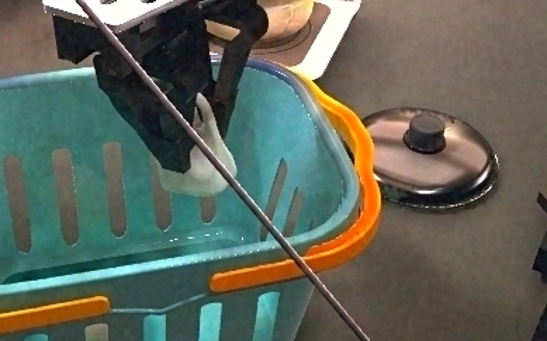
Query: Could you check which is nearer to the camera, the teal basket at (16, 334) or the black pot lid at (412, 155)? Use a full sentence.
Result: Comparing the teal basket at (16, 334) and the black pot lid at (412, 155), the smaller distance from the camera belongs to the teal basket.
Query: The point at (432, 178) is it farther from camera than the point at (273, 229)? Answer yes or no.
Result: yes
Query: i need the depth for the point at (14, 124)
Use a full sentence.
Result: Measured from the camera, the point at (14, 124) is 0.555 metres away.
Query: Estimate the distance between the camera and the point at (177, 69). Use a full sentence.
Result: The z-distance from the camera to the point at (177, 69) is 0.430 metres.
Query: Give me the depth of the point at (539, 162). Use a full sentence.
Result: In this image, the depth of the point at (539, 162) is roughly 0.722 metres.
